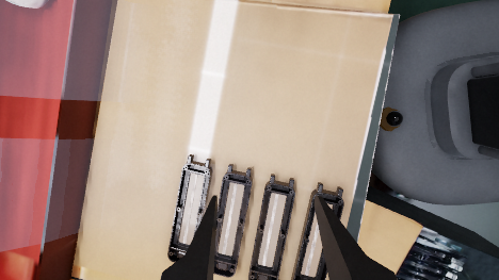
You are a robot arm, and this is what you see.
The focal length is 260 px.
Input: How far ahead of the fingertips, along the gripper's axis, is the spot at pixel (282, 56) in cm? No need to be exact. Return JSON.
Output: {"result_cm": 19}
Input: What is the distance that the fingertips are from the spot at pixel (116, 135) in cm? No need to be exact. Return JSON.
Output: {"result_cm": 25}
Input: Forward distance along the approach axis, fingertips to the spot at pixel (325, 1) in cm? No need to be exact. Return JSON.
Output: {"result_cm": 22}
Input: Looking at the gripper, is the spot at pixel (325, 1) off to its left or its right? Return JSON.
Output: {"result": "right"}
